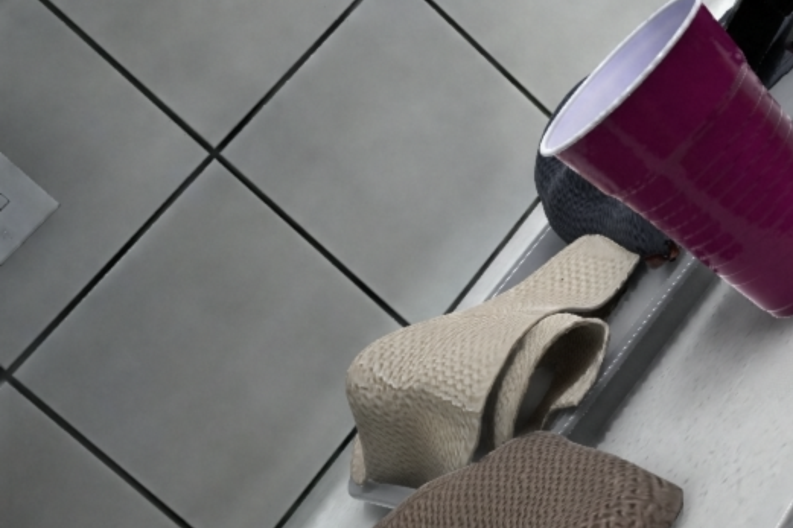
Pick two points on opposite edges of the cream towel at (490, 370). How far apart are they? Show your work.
Real span ~ 15.5 cm
Edges: (354, 439), (614, 308)
Span in pixels = sqrt((614 - 354)**2 + (439 - 308)**2) = 291 px
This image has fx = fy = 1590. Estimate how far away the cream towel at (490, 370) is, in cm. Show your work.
Depth = focal length * real span / span in pixels = 1590 * 15.5 / 291 = 84.7 cm
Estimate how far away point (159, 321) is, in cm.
106.4
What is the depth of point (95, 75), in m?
1.084
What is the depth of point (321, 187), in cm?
113.5
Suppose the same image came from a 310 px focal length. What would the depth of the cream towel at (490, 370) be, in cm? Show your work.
Depth = focal length * real span / span in pixels = 310 * 15.5 / 291 = 16.5 cm
